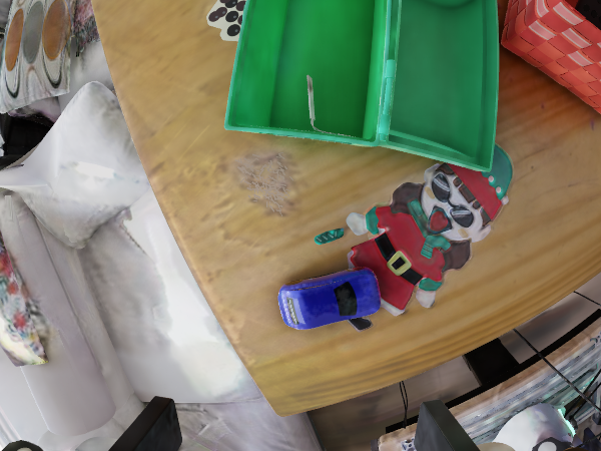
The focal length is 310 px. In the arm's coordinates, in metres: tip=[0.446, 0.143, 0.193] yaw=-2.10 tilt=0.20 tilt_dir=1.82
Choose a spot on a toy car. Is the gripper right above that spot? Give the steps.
Toy car: at (311, 305)
Where the gripper would land: (320, 312)
Gap right in the picture: about -0.007 m
Gap up in the picture: about 0.005 m
Picture right, in the arm's axes = (cos(yaw), sin(yaw)) = (cos(-2.10), sin(-2.10)) = (-0.505, -0.863)
Picture up, in the arm's axes = (-sin(yaw), cos(yaw)) = (0.863, -0.505)
Move = gap right * picture right + gap up * picture up = -0.007 * (-0.505, -0.863) + 0.005 * (0.863, -0.505) = (0.008, 0.004) m
New position = tip + move = (0.446, 0.143) + (0.008, 0.004) = (0.454, 0.147) m
Distance to move = sqrt(0.008^2 + 0.004^2) = 0.009 m
Lined up (within 0.02 m)? 0.009 < 0.02, so yes
